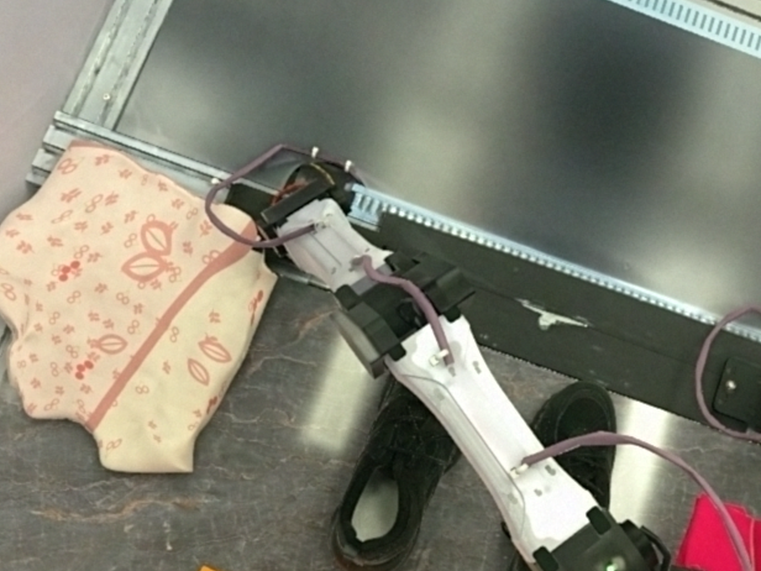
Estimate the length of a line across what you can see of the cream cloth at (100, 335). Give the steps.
True size ~ 29.0 cm
Edges: (45, 418), (197, 195)
Size in pixels = sqrt((197 - 45)**2 + (418 - 195)**2) = 270 px
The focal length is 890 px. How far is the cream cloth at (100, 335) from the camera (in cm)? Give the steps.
Depth = focal length * true size / size in pixels = 890 * 29.0 / 270 = 95.6 cm
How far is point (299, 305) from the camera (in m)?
1.014
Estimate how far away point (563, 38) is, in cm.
110.6
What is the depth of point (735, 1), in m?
1.144
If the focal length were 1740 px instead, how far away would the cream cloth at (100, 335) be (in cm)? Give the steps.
Depth = focal length * true size / size in pixels = 1740 * 29.0 / 270 = 186.9 cm
